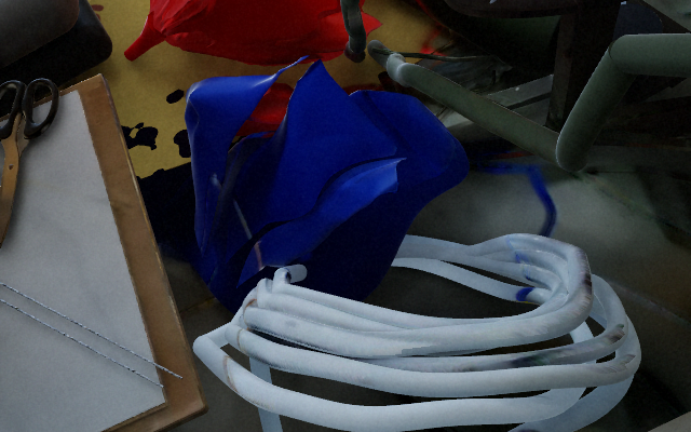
**Question:** Given the white board seen at (63, 198) and the blue flower seen at (319, 185), return the one closer to the camera. Answer in a sentence.
**Answer:** Comparing the white board seen at (63, 198) and the blue flower seen at (319, 185), the smaller distance from the camera belongs to the white board.

**Question:** I'm trying to tell which is farther from the camera, the bent grey-green tube seen at (659, 46) or point (138, 400). Answer in a sentence.
**Answer:** Of the bent grey-green tube seen at (659, 46) and point (138, 400), the camera is farther from point (138, 400).

**Question:** how much behind point (14, 359) is point (321, 134)
Measure in centimeters. Answer in a sentence.
**Answer:** Along the optical axis, point (321, 134) is offset behind point (14, 359) by 17.5 centimeters.

**Question:** Estimate depth: point (272, 238). Measure in centimeters. Answer in a sentence.
**Answer:** The range from the camera to point (272, 238) is 85.7 centimeters.

**Question:** what depth is point (506, 170) at
Measure in centimeters. Answer in a sentence.
**Answer:** Relative to the camera, point (506, 170) sits at a depth of 99.4 centimeters.

**Question:** Does the gap between the lens and point (91, 165) exceed 56 centimeters?
**Answer:** yes

**Question:** Give me the depth of point (579, 126). Measure in centimeters. Answer in a sentence.
**Answer:** Point (579, 126) sits 50.0 centimeters from the camera.

